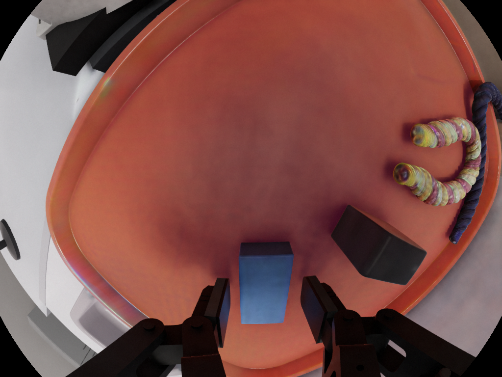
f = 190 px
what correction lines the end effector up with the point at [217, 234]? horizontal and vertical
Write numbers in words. Left by twenty-nine millimetres / up by thirty-four millimetres.
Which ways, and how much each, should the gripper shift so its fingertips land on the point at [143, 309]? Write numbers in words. Left by one hundred five millimetres / down by forty-seven millimetres / forward by twenty-six millimetres.
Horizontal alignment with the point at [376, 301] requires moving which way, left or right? Right.
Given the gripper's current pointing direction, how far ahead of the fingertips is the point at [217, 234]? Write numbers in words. Twelve millimetres.
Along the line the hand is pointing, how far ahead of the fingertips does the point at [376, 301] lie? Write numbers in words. Twenty-six millimetres.
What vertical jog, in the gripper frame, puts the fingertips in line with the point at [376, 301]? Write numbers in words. Down by forty-four millimetres.
